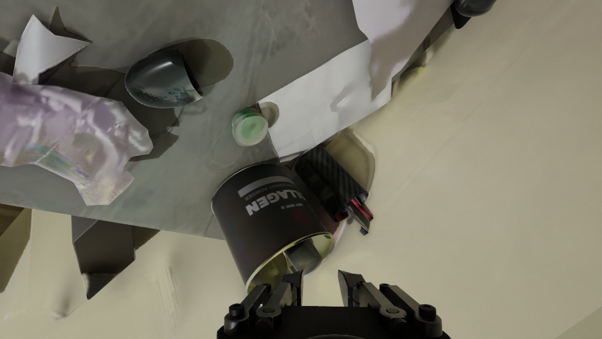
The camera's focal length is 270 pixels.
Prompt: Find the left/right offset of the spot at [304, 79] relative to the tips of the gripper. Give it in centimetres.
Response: left: 1.5

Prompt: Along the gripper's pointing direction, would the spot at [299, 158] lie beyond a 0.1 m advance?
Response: yes

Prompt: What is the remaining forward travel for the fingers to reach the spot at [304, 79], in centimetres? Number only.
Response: 9.1

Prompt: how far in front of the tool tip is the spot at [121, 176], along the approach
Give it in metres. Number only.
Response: 0.008

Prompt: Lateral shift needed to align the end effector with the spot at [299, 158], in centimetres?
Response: left: 2.5

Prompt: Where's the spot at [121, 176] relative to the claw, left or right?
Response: left

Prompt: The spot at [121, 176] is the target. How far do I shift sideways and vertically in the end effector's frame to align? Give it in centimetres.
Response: left: 17.9, up: 8.2

